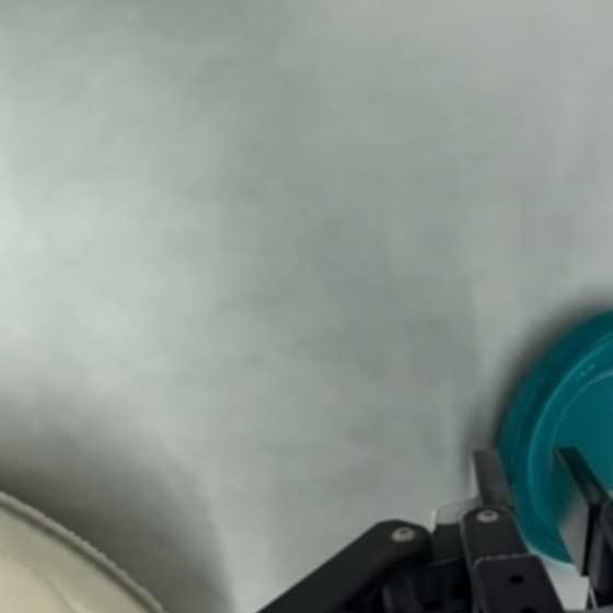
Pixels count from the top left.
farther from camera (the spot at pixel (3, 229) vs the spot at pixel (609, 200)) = The spot at pixel (609, 200)
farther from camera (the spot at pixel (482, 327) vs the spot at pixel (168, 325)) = The spot at pixel (482, 327)
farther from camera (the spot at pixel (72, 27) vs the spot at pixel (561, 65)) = The spot at pixel (561, 65)
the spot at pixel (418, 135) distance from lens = 155 mm
